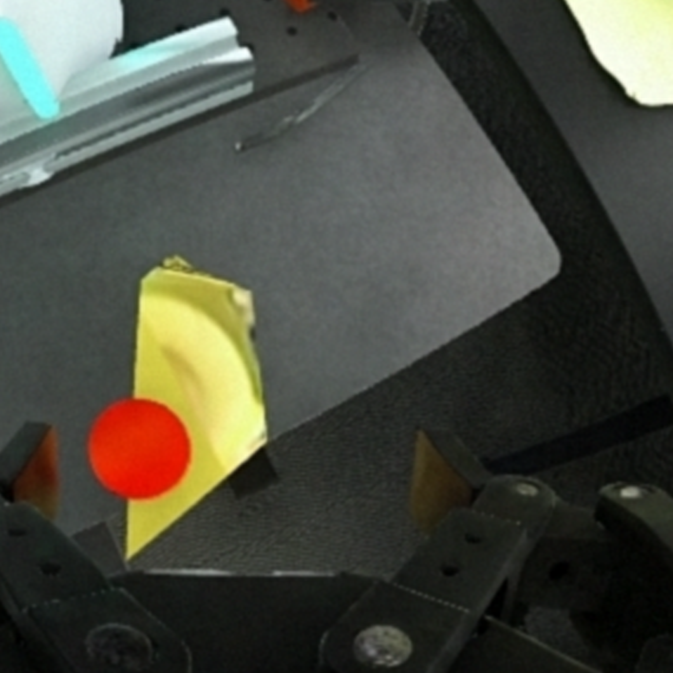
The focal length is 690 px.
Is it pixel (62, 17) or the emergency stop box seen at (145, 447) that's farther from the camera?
Pixel (62, 17)
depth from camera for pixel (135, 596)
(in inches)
Roughly 3.3 inches
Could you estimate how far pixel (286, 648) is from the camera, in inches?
Roughly 3.0 inches
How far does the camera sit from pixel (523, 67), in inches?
Roughly 20.8 inches
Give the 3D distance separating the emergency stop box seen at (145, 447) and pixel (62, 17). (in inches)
Roughly 6.9 inches
